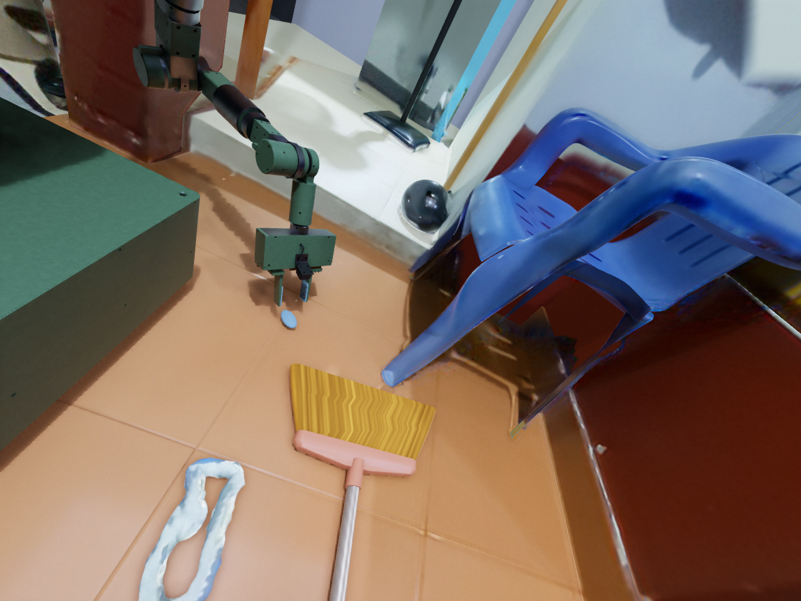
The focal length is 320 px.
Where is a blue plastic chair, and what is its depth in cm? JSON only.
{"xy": [702, 186], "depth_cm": 38.3}
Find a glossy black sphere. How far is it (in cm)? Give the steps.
Pixel: (432, 201)
Edge pixels: (414, 226), (436, 182)
Apparent size = √((436 − 414)² + (226 − 182)²) = 49 px
Physical size ≈ 17.5 cm
Distance from the camera = focal length × physical size / apparent size = 320 × 17.5 / 49 = 114.3 cm
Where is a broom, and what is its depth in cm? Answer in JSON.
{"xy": [329, 411], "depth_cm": 59.8}
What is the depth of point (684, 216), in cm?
42.2
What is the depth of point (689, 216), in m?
0.417
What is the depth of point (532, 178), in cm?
80.9
